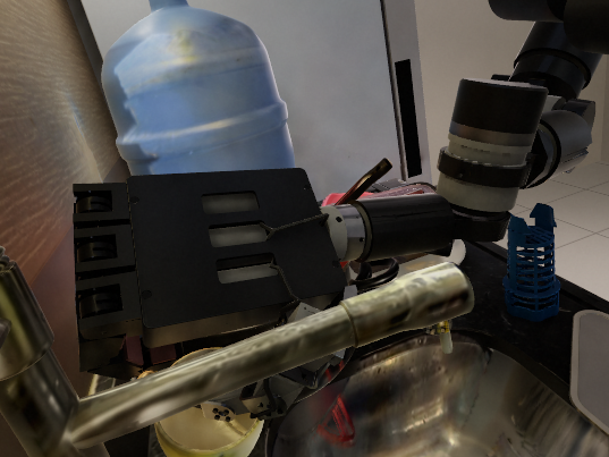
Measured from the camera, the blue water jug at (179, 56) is 54.9 cm away.
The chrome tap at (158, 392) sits 17.4 cm from the camera.
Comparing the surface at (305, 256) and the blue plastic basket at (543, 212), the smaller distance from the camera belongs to the surface at (305, 256).
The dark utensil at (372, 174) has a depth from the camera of 53.5 cm.
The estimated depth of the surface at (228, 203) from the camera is 29.7 cm.
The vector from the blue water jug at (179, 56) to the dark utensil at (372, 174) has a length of 30.2 cm.
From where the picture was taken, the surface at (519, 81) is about 59.3 cm away.
